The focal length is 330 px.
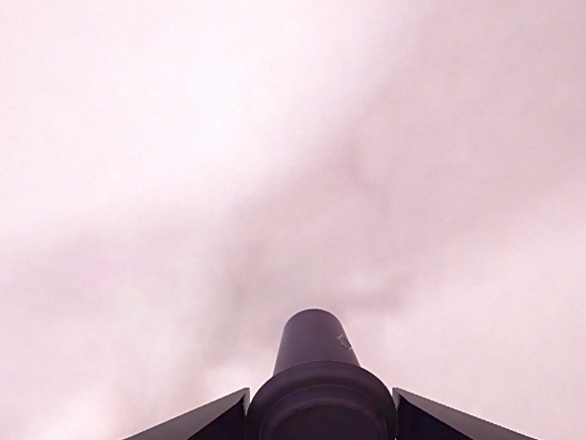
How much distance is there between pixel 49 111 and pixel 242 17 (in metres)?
0.08

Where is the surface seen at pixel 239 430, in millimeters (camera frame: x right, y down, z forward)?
(-12, 47, 73)

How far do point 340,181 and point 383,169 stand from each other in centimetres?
1.8

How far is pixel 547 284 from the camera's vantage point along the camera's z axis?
0.14m

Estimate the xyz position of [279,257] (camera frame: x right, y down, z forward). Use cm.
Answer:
(-0.6, 1.7, 14.6)

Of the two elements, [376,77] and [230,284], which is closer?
[376,77]

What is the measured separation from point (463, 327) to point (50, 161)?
0.636 feet

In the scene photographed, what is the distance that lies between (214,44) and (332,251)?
9.3 cm

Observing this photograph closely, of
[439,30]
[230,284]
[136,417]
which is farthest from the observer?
[136,417]

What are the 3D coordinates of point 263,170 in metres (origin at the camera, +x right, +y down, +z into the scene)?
(-0.012, -0.020, 0.134)

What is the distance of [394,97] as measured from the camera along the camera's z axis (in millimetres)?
123

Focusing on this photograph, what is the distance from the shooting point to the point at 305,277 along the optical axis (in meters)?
0.15

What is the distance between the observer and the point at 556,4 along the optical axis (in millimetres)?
115

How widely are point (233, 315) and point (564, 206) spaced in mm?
152

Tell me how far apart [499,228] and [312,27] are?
0.364 ft

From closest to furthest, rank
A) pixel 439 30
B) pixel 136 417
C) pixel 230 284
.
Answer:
1. pixel 439 30
2. pixel 230 284
3. pixel 136 417

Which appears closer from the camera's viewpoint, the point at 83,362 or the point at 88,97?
the point at 88,97

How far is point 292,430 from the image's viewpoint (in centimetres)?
7.3

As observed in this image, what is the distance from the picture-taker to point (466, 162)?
13.0 centimetres

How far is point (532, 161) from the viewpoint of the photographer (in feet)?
0.42

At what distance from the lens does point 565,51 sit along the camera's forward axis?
119 mm

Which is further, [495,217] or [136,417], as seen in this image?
[136,417]

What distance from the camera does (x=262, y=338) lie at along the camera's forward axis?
6.17 inches
